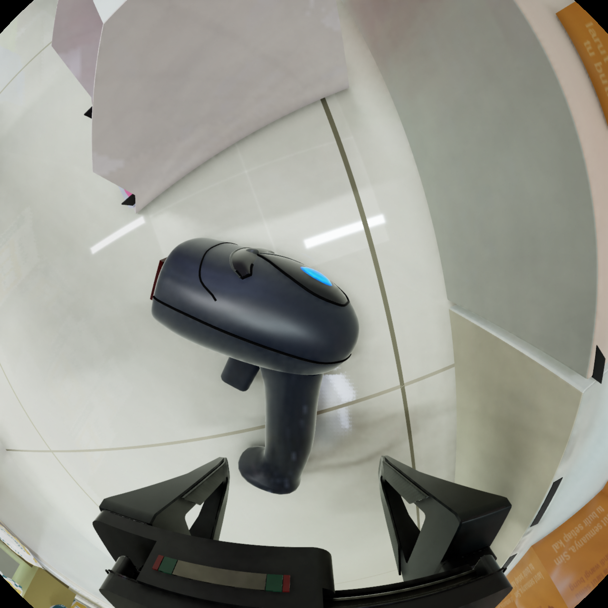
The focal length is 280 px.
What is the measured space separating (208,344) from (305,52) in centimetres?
13.0

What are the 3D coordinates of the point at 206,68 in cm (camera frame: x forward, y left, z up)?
(6.6, 3.2, 7.8)

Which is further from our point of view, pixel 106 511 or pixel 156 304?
pixel 156 304

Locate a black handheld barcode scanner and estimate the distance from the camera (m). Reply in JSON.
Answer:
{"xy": [289, 305], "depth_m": 0.107}

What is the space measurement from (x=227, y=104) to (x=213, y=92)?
1.3cm

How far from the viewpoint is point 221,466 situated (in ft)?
0.370

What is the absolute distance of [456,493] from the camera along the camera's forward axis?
0.071m

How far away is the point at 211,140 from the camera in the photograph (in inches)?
4.82

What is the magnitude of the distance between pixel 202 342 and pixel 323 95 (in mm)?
151

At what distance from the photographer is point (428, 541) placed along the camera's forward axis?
68mm

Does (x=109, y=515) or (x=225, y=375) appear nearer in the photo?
(x=109, y=515)

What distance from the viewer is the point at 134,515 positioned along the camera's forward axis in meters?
0.056

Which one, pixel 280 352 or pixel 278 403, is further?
pixel 278 403

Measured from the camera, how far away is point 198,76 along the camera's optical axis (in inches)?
2.67

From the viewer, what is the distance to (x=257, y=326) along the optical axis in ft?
0.340

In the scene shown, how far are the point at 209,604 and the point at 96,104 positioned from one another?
0.424 ft

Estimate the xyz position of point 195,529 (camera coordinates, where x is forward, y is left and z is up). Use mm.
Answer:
(93, 50, -104)

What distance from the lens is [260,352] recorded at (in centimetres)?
10.9
